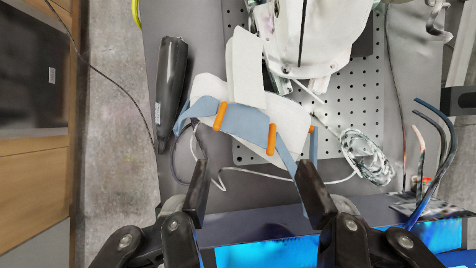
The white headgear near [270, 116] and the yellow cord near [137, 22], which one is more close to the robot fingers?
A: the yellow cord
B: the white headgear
B
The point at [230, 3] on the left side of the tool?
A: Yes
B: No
A
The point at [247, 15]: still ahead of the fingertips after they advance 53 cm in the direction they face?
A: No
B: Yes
A
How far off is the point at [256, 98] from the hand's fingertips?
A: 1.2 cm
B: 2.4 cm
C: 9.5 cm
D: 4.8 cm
C
